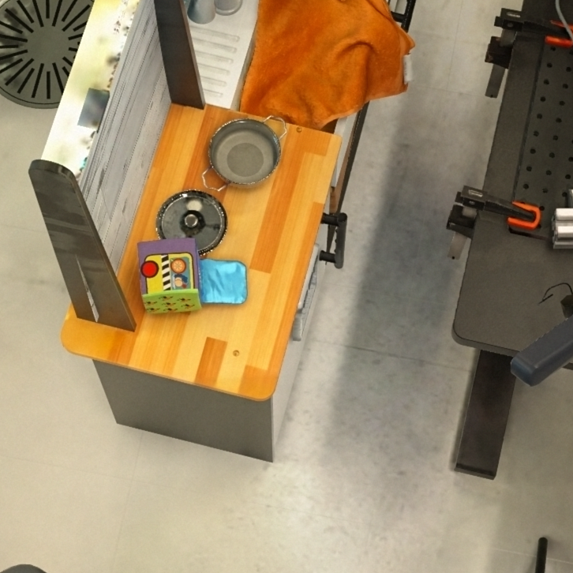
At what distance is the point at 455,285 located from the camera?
286.2cm

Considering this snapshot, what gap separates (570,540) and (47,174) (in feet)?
4.31

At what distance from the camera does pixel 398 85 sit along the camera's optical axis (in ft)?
7.99

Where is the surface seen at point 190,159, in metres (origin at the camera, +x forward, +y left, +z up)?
(2.313, 0.133, 0.177)

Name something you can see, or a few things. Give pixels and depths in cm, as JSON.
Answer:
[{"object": "colourful box", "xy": [176, 290], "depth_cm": 216.5}, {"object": "steel pan", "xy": [246, 144], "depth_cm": 231.9}]

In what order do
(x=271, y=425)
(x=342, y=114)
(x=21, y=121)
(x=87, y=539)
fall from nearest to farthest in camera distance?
(x=342, y=114)
(x=271, y=425)
(x=87, y=539)
(x=21, y=121)

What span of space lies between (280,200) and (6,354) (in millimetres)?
741

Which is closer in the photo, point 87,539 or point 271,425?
point 271,425

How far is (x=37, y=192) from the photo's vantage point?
1.81 metres

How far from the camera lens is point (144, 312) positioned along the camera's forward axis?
223.9 centimetres

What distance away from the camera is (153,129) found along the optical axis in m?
2.27

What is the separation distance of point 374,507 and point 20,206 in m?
0.81

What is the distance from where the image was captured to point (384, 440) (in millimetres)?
2772

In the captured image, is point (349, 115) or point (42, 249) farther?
point (42, 249)

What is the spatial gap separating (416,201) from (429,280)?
5.82 inches

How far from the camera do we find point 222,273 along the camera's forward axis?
2.25 m

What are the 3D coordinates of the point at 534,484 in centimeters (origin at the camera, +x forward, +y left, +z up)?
(274.7, -41.1, -32.8)

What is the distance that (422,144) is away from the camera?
294.8cm
